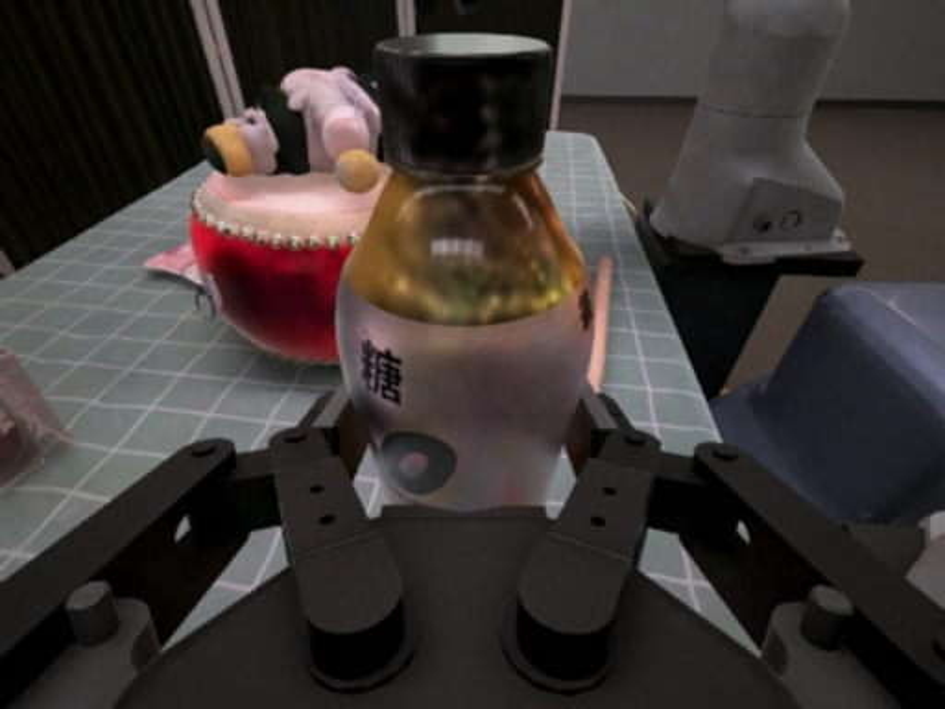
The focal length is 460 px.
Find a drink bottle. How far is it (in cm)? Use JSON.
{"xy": [469, 274], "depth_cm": 8.6}
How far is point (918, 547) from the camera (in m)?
0.255
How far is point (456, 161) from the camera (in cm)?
7.8
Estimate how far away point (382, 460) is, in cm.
12.2
